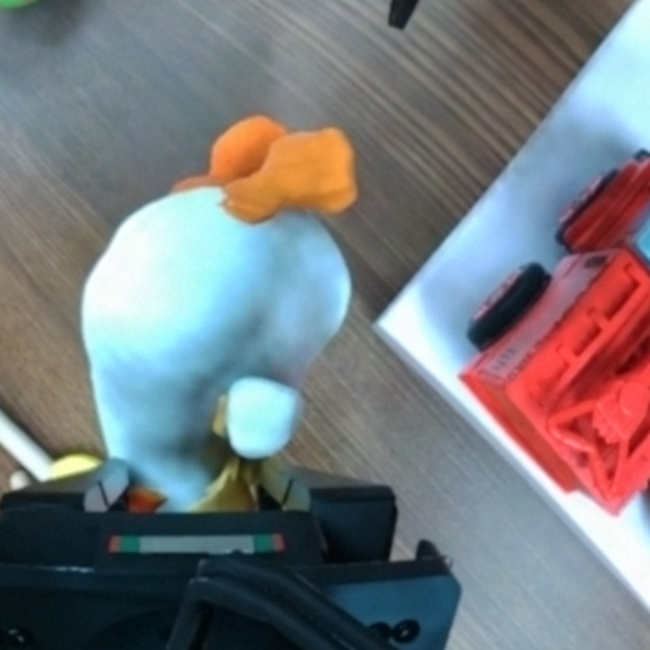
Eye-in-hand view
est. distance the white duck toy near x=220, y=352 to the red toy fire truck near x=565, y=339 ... 3.3 inches
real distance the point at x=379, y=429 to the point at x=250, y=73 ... 7.6 inches
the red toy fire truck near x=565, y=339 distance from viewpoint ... 5.2 inches
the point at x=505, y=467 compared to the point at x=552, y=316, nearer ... the point at x=552, y=316
